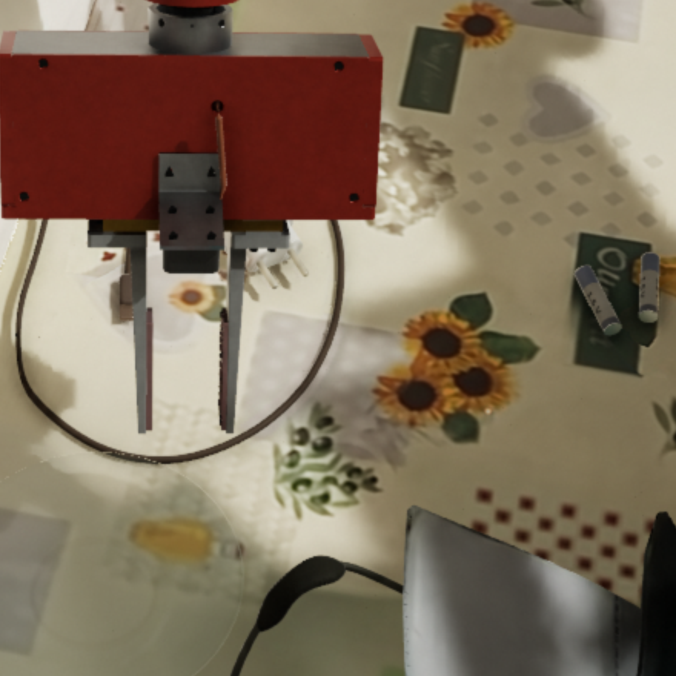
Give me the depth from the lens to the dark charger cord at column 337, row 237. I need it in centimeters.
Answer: 108.1 cm
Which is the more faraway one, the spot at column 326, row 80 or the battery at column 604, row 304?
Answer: the battery at column 604, row 304
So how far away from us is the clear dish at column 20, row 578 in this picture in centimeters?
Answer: 93.1 cm
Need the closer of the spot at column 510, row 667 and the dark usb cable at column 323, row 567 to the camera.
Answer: the spot at column 510, row 667
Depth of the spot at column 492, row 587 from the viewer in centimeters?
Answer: 80.0 cm
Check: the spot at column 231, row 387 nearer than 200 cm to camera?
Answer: yes
